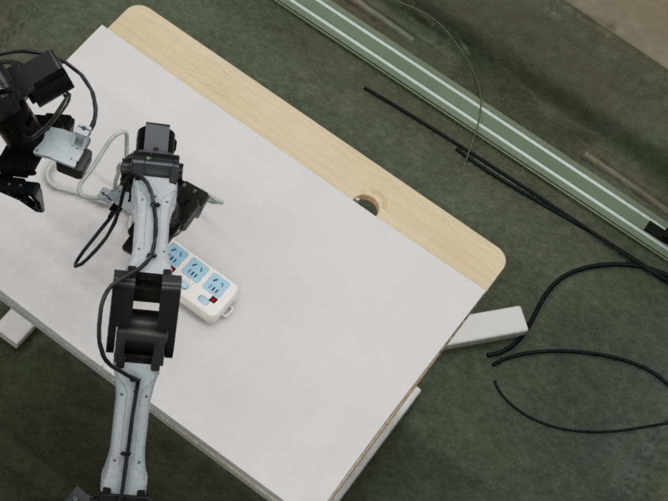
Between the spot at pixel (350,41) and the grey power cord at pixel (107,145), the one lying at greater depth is the spot at pixel (350,41).
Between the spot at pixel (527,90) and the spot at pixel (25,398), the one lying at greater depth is the spot at pixel (527,90).
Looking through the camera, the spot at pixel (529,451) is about 3.31 m away.
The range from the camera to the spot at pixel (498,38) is 3.79 m.
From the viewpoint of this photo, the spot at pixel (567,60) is 3.79 m away.
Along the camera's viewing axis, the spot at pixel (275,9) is 3.72 m out.
